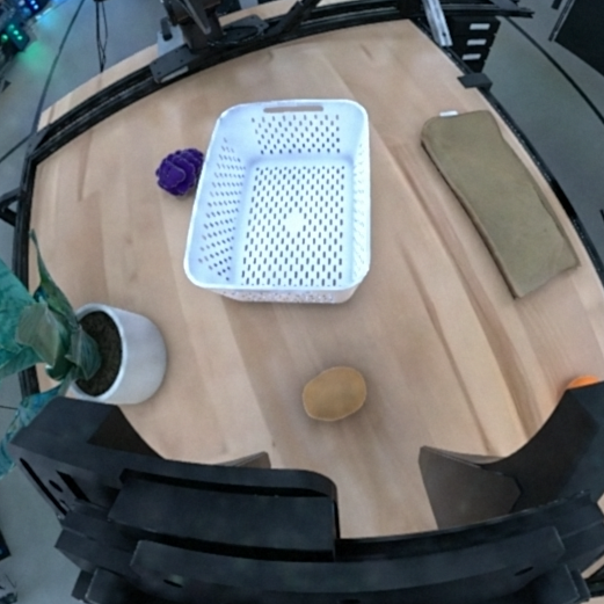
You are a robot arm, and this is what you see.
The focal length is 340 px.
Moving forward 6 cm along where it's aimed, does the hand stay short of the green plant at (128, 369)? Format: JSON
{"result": true}
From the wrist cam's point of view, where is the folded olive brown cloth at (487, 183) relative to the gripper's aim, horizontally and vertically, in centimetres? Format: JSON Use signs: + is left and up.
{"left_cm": -17.5, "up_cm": 11.4}
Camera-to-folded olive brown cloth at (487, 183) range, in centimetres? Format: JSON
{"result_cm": 35.3}
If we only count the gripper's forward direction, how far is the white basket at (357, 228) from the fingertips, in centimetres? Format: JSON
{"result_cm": 20.4}
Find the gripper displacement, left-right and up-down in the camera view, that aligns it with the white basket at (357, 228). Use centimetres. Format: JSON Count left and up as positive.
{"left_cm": -1.8, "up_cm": 6.7}
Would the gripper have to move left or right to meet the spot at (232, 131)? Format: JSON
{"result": "left"}
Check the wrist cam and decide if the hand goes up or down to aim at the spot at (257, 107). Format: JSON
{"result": "up"}
